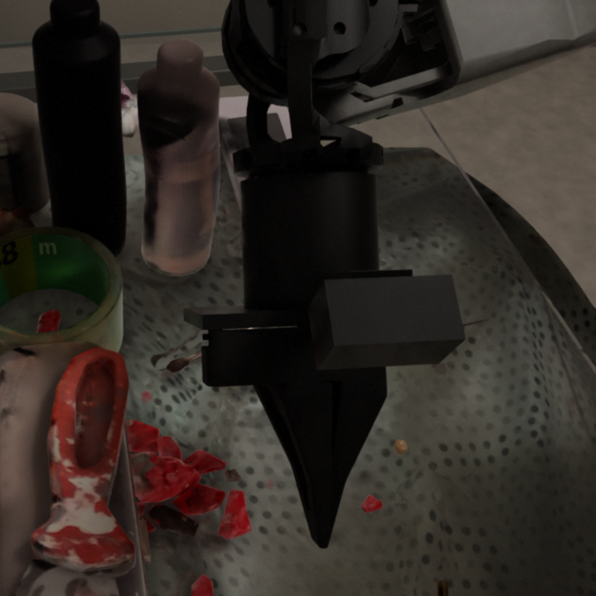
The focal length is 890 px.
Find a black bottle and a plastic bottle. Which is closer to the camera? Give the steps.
Black bottle: at (61, 50), depth ≈ 46.4 cm
Plastic bottle: at (192, 202), depth ≈ 52.4 cm
Depths: 46.4 < 52.4
Answer: black bottle
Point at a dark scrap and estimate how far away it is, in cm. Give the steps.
Position in the image: (162, 513)
Edge pixels: (149, 510), (196, 532)
Size in pixels = √((196 - 149)² + (532 - 510)²) = 52 px
Physical size ≈ 2.6 cm
Distance from the camera = focal length · physical size / size in pixels = 890 · 2.6 / 52 = 44.5 cm
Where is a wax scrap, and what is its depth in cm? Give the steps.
Position in the image: (189, 502)
Edge pixels: (183, 512), (217, 488)
Size in pixels = √((217 - 183)² + (512 - 488)²) = 42 px
Physical size ≈ 2.1 cm
Distance from the camera = focal length · physical size / size in pixels = 890 · 2.1 / 42 = 44.5 cm
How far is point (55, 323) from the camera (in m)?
0.533
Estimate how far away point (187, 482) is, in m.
0.456
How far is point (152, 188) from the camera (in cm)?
52.5
